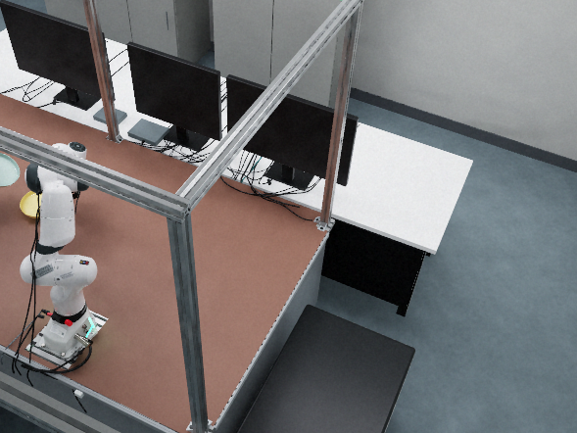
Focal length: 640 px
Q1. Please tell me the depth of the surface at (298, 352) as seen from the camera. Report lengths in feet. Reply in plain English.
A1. Its depth is about 8.6 feet.

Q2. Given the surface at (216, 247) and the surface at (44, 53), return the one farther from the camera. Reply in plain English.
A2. That's the surface at (44, 53).

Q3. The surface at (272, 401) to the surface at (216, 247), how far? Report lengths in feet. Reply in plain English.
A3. 2.3 feet

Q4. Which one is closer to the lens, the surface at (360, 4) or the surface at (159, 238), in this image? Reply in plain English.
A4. The surface at (360, 4), it seems.

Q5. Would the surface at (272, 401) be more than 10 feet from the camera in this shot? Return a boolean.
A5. False

